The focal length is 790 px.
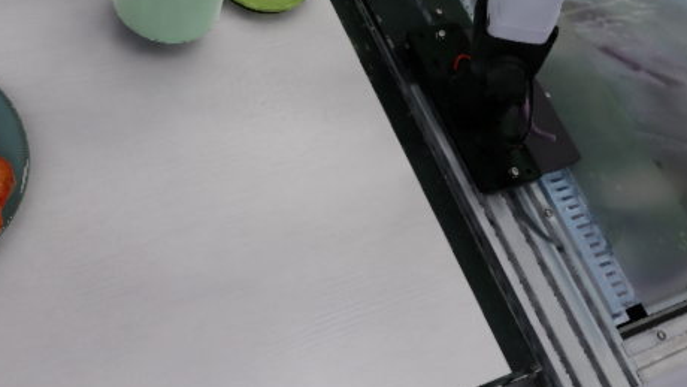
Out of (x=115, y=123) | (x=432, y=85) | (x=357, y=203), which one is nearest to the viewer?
(x=115, y=123)

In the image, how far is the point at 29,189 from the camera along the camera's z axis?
667mm

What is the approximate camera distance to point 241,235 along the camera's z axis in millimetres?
718

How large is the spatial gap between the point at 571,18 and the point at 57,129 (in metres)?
0.62

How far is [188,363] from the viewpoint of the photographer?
2.143 feet

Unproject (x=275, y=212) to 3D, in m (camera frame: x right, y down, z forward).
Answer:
(-0.064, 0.018, 0.740)

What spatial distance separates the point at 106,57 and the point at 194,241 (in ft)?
0.68

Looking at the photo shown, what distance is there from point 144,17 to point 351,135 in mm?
237

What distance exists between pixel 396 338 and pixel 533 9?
311 millimetres

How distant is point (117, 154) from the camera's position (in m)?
0.71

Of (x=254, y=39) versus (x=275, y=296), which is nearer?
(x=275, y=296)

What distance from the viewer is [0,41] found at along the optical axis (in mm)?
717

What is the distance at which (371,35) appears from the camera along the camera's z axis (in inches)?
34.98

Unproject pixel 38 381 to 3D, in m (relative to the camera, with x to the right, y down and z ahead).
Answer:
(-0.240, 0.148, 0.606)

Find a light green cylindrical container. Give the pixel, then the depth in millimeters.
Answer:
[168,9], 697 millimeters

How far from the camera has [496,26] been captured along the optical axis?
0.70m

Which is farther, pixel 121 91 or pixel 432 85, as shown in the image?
pixel 432 85

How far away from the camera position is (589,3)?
3.300ft
